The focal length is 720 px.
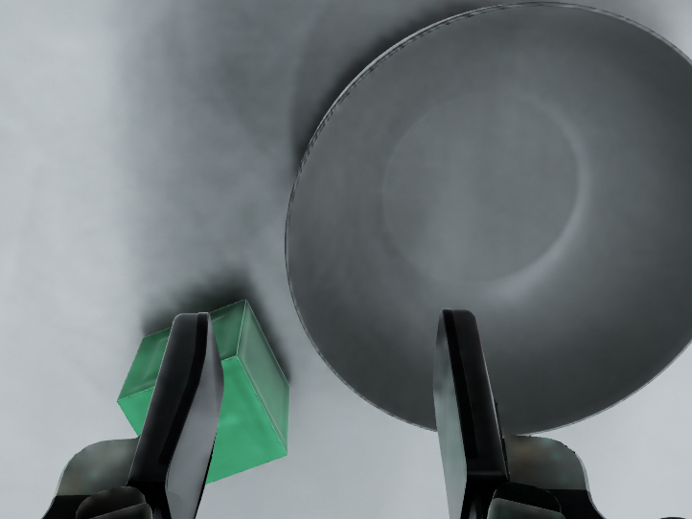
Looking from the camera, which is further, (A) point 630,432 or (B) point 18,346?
(A) point 630,432

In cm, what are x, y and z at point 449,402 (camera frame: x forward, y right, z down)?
(12.4, 1.8, 2.5)

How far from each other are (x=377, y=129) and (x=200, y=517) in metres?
0.23

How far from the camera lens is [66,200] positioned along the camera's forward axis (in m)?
0.32

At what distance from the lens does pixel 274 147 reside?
1.034 ft

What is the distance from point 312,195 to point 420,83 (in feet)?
0.21

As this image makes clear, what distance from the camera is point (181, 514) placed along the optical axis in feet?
0.39

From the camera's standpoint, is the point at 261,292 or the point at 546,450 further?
the point at 261,292

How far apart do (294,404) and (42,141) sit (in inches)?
6.81

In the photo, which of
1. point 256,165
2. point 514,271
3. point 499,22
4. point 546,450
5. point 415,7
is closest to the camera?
point 546,450

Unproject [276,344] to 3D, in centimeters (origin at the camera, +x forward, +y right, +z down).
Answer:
(35.4, -3.4, 4.2)

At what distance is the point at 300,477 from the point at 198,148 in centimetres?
18.5

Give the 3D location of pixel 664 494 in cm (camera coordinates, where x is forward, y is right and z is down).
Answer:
(40.7, 18.1, 13.4)

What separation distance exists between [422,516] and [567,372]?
0.453 feet

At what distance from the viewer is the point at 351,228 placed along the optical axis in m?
0.32

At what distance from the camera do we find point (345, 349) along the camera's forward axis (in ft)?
0.98

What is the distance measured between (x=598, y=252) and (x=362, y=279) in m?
0.11

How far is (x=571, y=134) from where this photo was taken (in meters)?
0.32

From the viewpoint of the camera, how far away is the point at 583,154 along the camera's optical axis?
12.56 inches

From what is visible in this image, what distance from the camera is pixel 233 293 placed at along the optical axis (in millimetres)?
341

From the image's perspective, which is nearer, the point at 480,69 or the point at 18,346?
the point at 480,69

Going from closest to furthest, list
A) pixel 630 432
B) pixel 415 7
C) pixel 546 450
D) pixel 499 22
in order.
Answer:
pixel 546 450
pixel 499 22
pixel 415 7
pixel 630 432

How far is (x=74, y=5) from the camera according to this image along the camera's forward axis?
0.943ft
